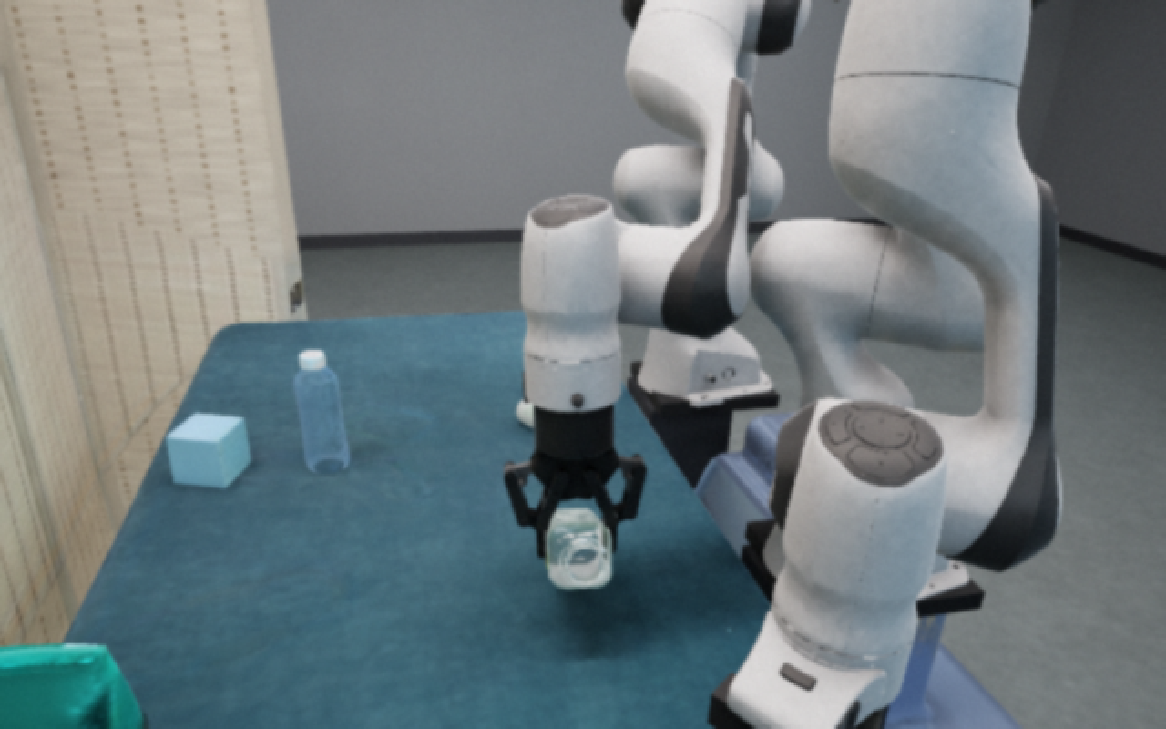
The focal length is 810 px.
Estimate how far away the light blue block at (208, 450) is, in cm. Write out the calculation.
True span: about 9.8 cm
Endpoints: (208, 414), (208, 486)
Apparent span = 486 - 414 = 72 px
Distance from the camera = focal length * true span / apparent span = 810 * 9.8 / 72 = 110.3 cm
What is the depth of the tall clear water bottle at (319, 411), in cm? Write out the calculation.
True span: about 14.4 cm
Endpoints: (313, 370), (330, 473)
Apparent span = sqrt((330 - 313)^2 + (473 - 370)^2) = 104 px
Distance from the camera = focal length * true span / apparent span = 810 * 14.4 / 104 = 112.2 cm
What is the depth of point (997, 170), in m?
0.478
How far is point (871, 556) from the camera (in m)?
0.450
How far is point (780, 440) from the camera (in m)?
0.559
